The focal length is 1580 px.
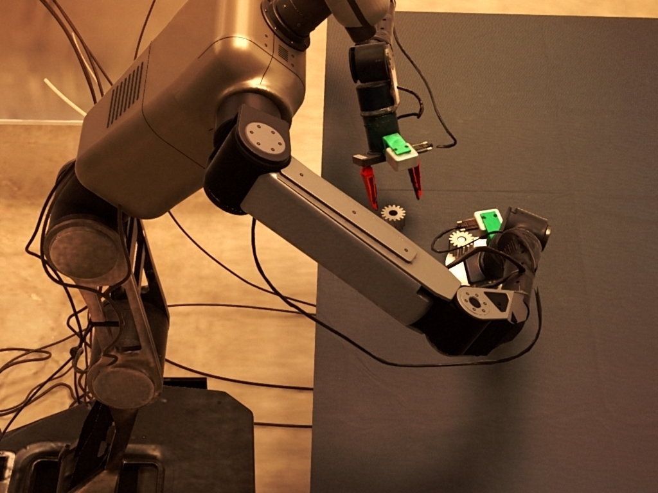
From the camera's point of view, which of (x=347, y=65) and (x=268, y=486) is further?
(x=268, y=486)

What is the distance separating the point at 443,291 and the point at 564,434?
0.402 metres

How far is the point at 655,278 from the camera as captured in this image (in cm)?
261.1

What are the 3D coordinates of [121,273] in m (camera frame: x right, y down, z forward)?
(-0.326, 0.043, 2.479)

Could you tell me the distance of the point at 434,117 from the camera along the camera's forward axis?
2.928 metres

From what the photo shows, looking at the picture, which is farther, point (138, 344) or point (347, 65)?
point (347, 65)

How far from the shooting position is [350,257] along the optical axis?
2.085 m

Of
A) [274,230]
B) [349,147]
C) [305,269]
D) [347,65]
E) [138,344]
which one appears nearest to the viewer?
[274,230]

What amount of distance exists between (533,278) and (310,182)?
0.371 meters

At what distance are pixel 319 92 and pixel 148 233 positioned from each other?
74.8 cm

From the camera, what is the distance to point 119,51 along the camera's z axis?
140.33 inches

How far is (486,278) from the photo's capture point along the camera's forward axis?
2481 millimetres

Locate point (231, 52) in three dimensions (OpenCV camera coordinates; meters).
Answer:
(-0.134, -0.265, 2.156)

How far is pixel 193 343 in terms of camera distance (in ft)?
12.265

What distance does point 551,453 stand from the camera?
2.326m

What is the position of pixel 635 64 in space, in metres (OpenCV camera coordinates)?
(0.594, -0.353, 3.062)

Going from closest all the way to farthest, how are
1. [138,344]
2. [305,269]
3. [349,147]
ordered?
[138,344]
[349,147]
[305,269]

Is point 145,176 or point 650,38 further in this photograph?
point 650,38

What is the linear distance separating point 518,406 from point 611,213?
494mm

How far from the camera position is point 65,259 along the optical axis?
8.018ft

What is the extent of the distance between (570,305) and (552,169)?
0.349 m

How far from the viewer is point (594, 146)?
9.415ft

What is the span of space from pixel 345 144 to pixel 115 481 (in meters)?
0.738
